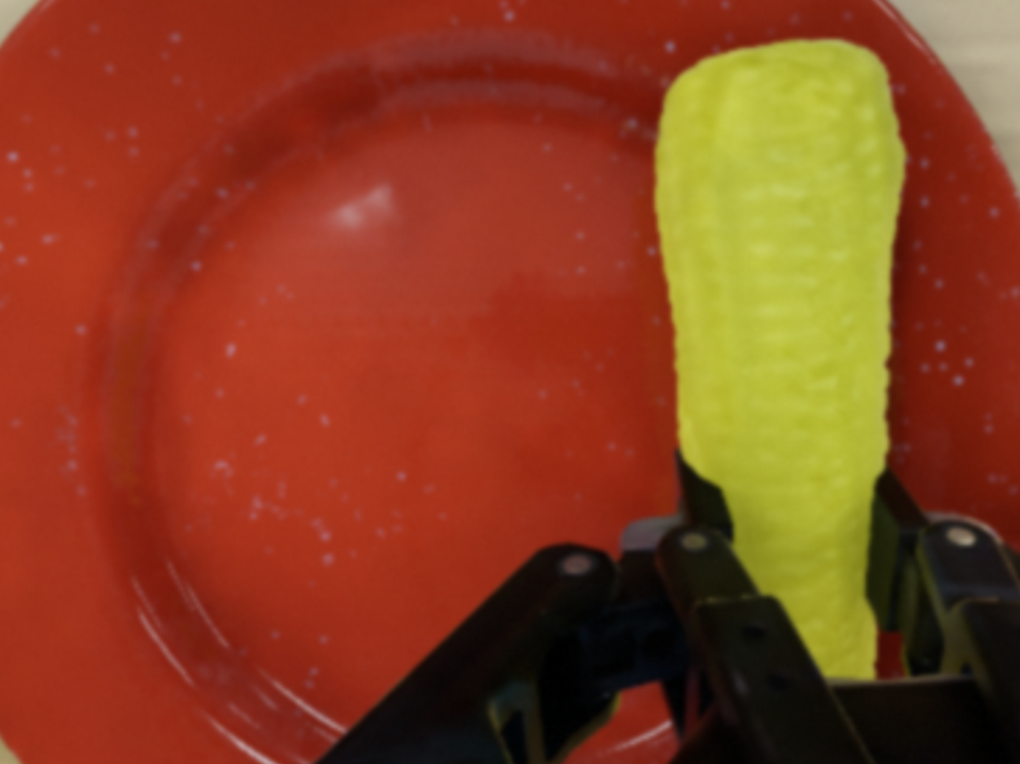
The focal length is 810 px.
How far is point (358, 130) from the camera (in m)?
0.187
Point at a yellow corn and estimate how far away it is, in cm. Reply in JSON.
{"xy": [782, 352], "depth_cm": 13.8}
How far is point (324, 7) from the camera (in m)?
0.169
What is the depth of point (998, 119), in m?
0.193
